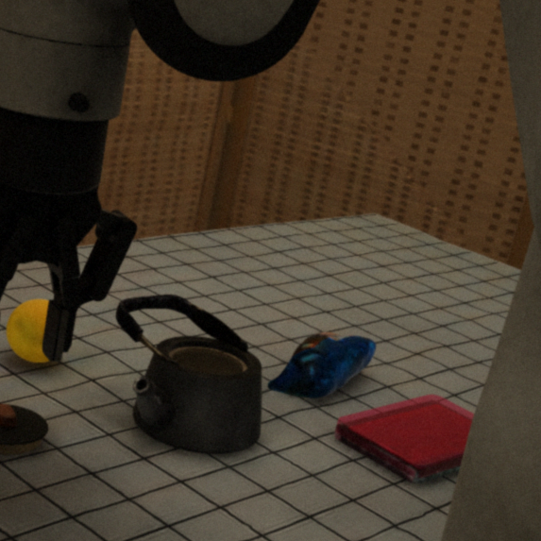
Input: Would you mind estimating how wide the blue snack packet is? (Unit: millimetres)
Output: 50 mm.
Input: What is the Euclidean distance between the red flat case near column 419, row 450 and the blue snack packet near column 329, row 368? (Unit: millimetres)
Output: 119 mm.
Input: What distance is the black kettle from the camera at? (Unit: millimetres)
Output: 883 mm.
